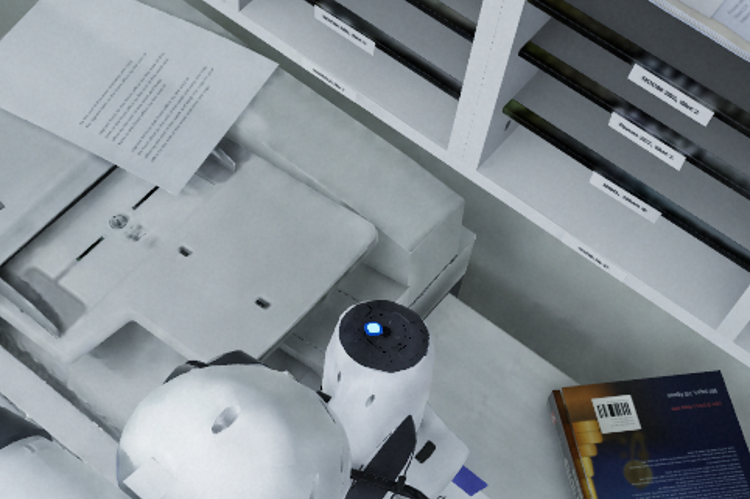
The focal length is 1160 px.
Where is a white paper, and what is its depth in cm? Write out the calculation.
Location: (98, 52)
Endpoints: (15, 24), (228, 130)
Size in pixels = √((228 - 15)² + (130 - 24)²) = 238 px
Real size ≈ 28.3 cm
Depth = focal length · real size / size in pixels = 1160 · 28.3 / 238 = 137.9 cm
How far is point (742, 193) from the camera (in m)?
0.796
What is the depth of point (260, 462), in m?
0.538
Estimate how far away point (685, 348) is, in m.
1.461
